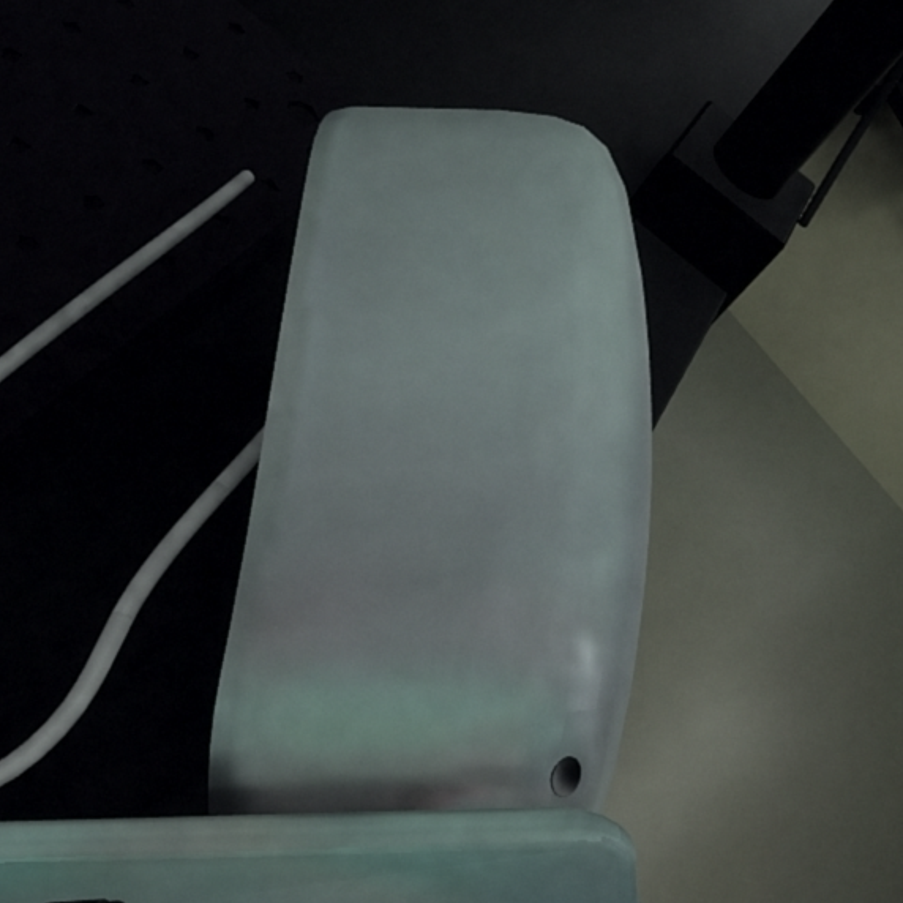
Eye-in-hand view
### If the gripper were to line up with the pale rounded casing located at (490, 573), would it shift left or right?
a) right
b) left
b) left

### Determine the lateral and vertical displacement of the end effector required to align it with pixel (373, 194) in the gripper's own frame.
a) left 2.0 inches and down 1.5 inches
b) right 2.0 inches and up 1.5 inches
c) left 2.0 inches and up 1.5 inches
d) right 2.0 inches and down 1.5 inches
c) left 2.0 inches and up 1.5 inches

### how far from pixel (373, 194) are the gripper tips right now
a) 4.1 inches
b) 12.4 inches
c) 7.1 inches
c) 7.1 inches

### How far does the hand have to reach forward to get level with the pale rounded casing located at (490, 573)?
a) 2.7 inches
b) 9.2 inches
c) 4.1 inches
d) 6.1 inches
c) 4.1 inches

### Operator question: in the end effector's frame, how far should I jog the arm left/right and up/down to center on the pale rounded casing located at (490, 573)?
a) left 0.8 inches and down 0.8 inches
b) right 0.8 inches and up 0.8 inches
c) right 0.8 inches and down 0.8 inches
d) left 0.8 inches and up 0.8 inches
a) left 0.8 inches and down 0.8 inches

